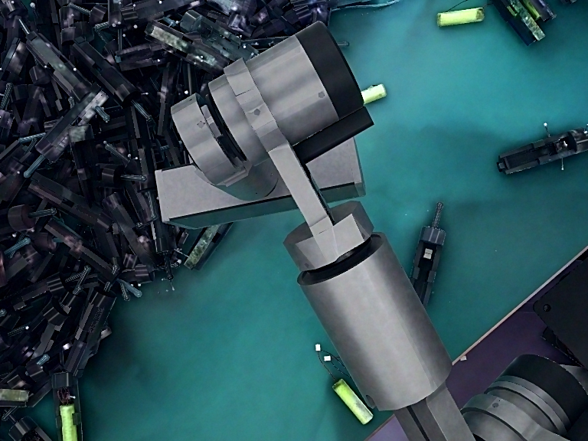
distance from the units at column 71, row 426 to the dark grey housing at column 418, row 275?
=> 41.0 centimeters
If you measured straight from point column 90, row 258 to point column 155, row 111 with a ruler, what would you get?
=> 18.0 centimeters
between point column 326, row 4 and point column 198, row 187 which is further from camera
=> point column 326, row 4
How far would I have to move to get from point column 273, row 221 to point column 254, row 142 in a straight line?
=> 38.8 centimeters
